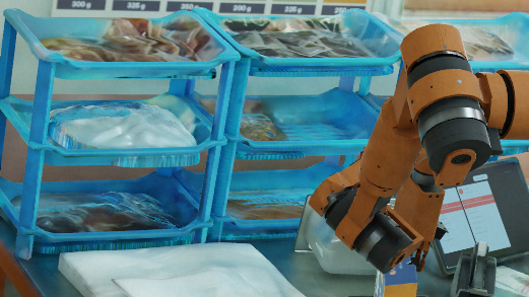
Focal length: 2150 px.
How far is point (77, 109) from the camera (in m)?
3.24
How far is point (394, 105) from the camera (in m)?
2.61
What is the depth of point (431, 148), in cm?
244.3
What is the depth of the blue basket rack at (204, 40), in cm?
327.3
